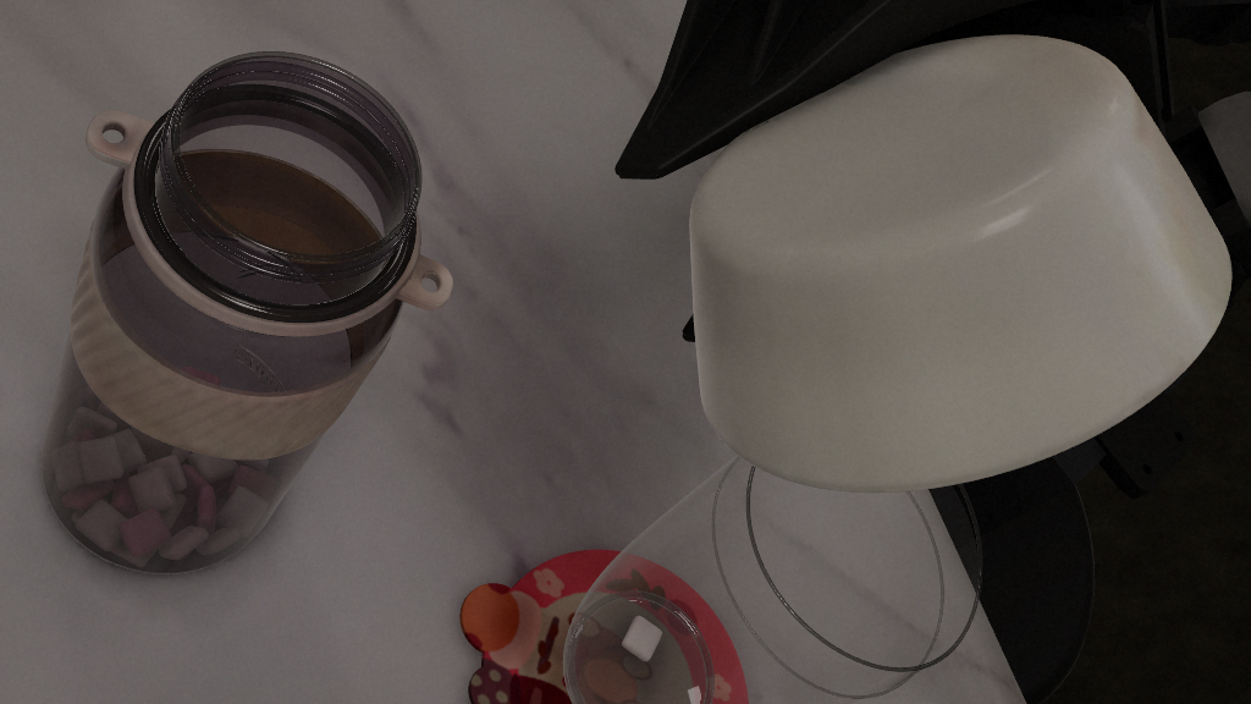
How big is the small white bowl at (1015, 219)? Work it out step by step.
Real span ≈ 10.7 cm
Edges: (701, 395), (1173, 153)
Span in the image = √((1173 - 701)² + (395 - 153)²) = 530 px
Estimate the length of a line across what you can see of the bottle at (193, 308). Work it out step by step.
Real span ≈ 8.5 cm
Edges: (74, 292), (390, 336)
Span in the image = √((390 - 74)² + (336 - 292)²) = 319 px
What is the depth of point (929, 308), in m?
0.247
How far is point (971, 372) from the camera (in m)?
0.249
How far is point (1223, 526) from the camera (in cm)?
184.1
